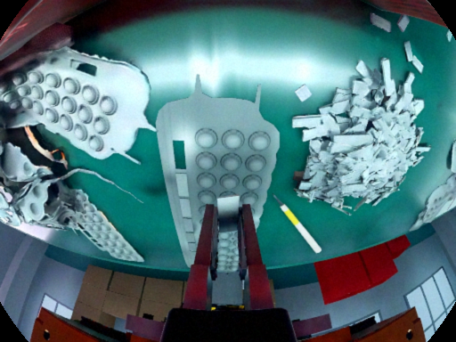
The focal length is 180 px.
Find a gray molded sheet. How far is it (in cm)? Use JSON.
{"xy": [234, 134], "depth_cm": 14.9}
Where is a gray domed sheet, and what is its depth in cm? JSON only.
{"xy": [108, 120], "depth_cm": 13.9}
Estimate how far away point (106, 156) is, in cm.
16.1
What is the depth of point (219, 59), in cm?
11.7
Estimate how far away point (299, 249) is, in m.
0.279
